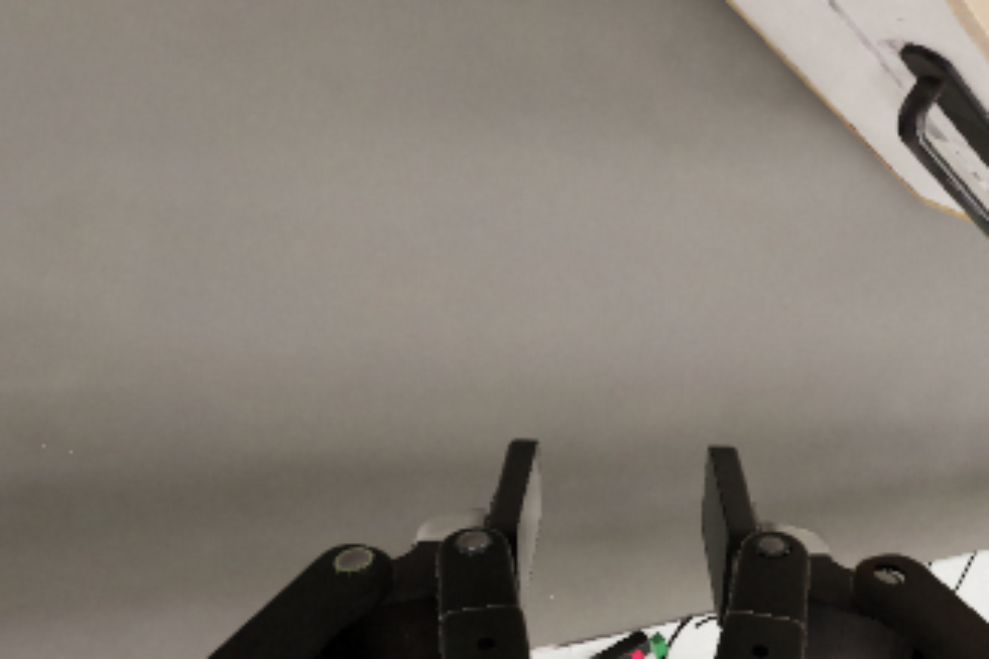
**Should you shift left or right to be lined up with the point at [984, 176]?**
Hmm, right.

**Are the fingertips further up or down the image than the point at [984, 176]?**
The fingertips are further down in the image.

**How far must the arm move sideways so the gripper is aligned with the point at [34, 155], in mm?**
Roughly 255 millimeters to the left for the point at [34, 155].

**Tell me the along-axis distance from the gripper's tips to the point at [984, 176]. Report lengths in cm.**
About 37.8 centimeters.

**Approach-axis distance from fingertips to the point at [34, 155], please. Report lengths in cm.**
21.7 centimeters in the pointing direction.

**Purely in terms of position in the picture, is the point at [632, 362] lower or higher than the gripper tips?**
In the picture, the point at [632, 362] appears higher than the gripper tips.

